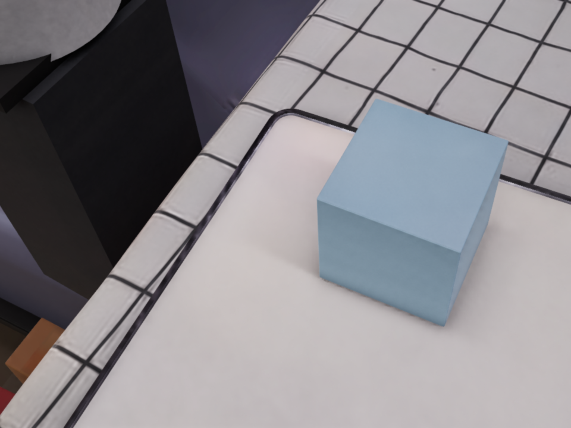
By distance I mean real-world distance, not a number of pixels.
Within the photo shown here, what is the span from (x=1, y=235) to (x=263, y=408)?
0.621 metres

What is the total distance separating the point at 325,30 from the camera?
1.700ft

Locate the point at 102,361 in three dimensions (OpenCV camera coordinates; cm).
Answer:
(-9.3, 7.5, 38.4)

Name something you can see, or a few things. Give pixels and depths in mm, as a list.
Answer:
- blue cube (404, 159): 352 mm

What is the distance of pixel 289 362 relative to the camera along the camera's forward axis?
372 mm

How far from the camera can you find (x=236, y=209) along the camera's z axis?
43.0cm

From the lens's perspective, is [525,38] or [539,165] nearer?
[539,165]

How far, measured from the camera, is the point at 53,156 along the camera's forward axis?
0.548 meters

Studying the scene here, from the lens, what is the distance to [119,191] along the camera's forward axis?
24.66 inches

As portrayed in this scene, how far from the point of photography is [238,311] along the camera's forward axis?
0.391 m

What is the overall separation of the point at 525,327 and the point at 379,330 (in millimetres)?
74

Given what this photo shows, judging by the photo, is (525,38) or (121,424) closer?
(121,424)

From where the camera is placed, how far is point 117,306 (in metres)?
0.403

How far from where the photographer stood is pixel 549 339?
369 mm

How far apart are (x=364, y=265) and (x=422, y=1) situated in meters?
0.248

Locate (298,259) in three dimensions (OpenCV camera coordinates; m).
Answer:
(0.007, 0.025, 0.407)

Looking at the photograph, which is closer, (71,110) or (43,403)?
(43,403)

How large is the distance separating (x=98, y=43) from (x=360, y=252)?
0.278 metres
